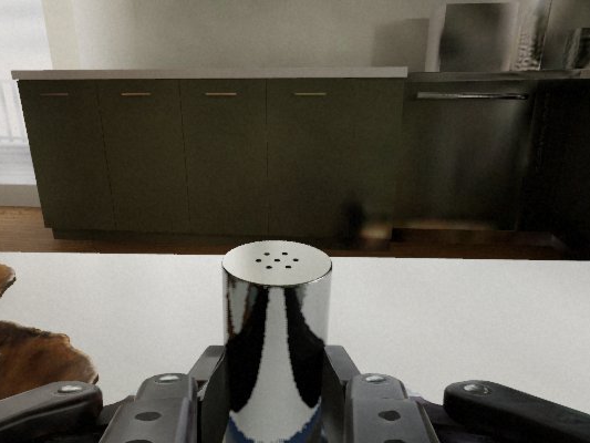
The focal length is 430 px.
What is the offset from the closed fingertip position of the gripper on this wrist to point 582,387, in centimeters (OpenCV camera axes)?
(16.6, 4.4, 11.3)

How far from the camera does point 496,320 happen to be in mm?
311

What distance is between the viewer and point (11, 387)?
176mm

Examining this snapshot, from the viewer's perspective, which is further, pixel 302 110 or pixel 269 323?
pixel 302 110

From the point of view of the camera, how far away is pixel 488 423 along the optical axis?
7.7cm

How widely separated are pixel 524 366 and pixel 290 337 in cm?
20.8

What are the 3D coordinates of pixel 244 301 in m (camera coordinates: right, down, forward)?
(-0.014, 0.022, 0.116)

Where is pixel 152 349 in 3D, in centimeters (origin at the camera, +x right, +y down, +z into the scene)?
(-9.1, 8.2, 27.3)

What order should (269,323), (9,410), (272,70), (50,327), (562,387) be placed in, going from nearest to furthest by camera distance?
(9,410) → (269,323) → (562,387) → (50,327) → (272,70)

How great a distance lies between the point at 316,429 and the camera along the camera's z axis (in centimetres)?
13.6

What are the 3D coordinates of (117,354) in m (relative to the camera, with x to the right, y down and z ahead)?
(-0.111, 0.083, 0.267)

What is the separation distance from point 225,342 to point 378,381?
0.055 metres

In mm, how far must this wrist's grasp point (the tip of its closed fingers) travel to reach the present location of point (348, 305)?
201

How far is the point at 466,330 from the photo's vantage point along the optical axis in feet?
0.980

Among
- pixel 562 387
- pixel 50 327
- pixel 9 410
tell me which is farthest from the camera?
pixel 50 327

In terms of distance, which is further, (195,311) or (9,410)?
(195,311)

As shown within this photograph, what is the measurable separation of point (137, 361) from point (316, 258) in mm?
183

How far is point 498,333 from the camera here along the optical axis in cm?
29.6

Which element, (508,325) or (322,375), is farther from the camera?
(508,325)

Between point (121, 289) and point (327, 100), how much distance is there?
1810 millimetres

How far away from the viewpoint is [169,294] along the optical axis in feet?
1.123

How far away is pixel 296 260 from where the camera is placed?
127 millimetres

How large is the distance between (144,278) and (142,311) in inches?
2.23

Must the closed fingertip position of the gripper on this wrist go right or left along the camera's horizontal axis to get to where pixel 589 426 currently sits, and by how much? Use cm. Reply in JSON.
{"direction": "right", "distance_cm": 5.2}

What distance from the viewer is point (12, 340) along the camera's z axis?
0.197 metres

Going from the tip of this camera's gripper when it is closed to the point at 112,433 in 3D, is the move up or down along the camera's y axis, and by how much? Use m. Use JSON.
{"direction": "up", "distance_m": 0.021}

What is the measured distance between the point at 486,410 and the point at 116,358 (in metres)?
0.241
